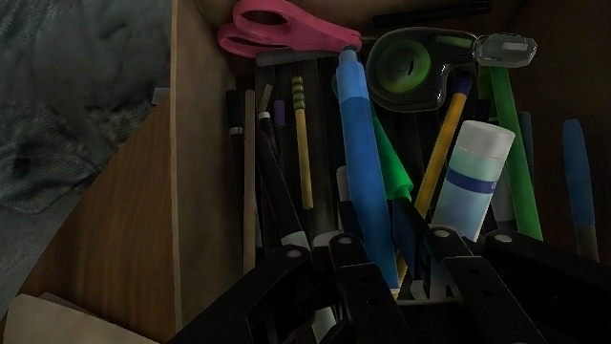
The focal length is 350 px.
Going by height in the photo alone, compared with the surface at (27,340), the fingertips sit higher.
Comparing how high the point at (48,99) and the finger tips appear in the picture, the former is higher.
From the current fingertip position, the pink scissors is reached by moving 3 centimeters left, 9 centimeters up and 6 centimeters forward.
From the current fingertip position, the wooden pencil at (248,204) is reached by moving 6 centimeters left, 0 centimeters up and 1 centimeter forward.
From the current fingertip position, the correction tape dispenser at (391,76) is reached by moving 2 centimeters right, 6 centimeters up and 5 centimeters forward.
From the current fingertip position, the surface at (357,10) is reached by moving 0 centimeters left, 10 centimeters up and 7 centimeters forward.
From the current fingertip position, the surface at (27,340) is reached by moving 21 centimeters left, 9 centimeters down and 2 centimeters forward.
